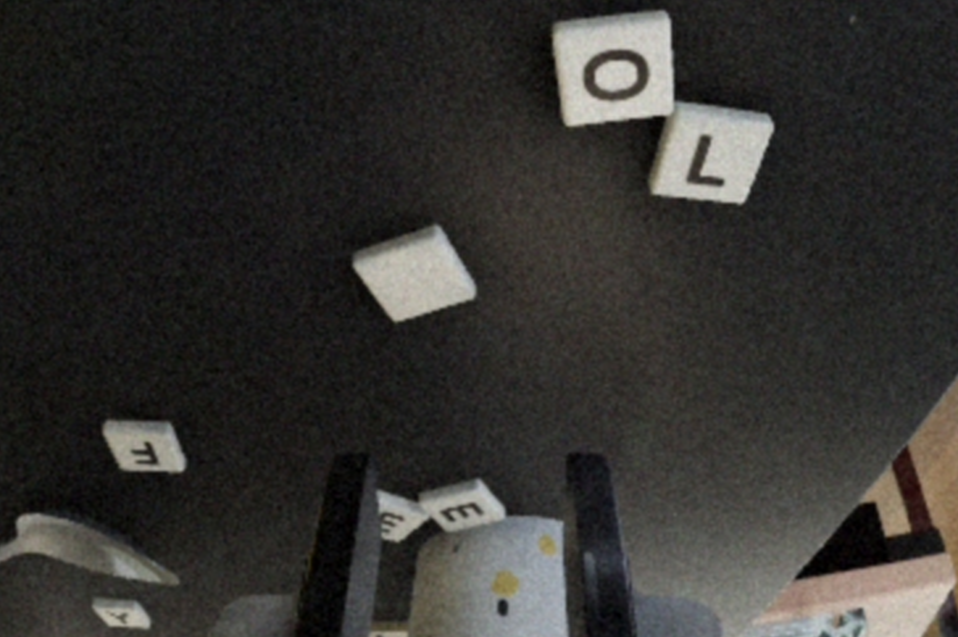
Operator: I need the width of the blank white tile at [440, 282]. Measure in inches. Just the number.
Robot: 0.7
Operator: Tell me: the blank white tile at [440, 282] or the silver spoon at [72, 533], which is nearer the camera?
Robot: blank white tile
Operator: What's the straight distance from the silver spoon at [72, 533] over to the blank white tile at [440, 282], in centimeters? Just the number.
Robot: 16.8
